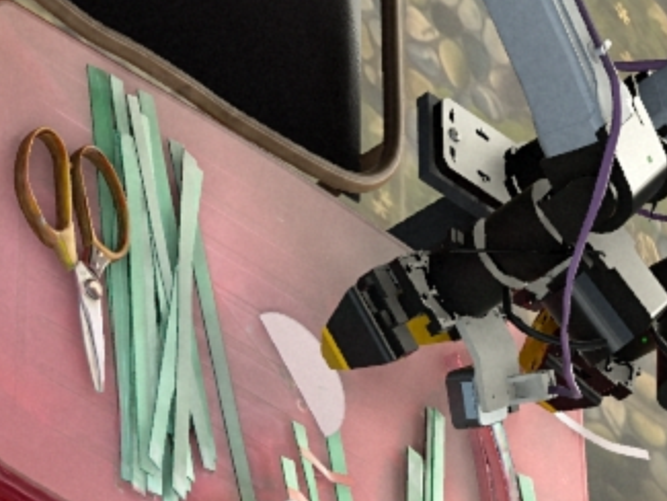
how far away is the green strip at (185, 235) from the camera in this shot
No need to be exact. -> In camera coordinates, the green strip at (185, 235) has a depth of 4.2 meters.
Report the depth value at the scissors at (87, 294). No need to be exact. -> Relative to the camera, the scissors at (87, 294) sits at a depth of 4.1 meters.
So how far away from us is the flat semicircle at (306, 370) in this picture? No need to be exact. -> The flat semicircle at (306, 370) sits 4.2 meters from the camera.
Camera distance of pixel (606, 1)? No need to be exact. -> Pixel (606, 1) is at a depth of 5.8 meters.
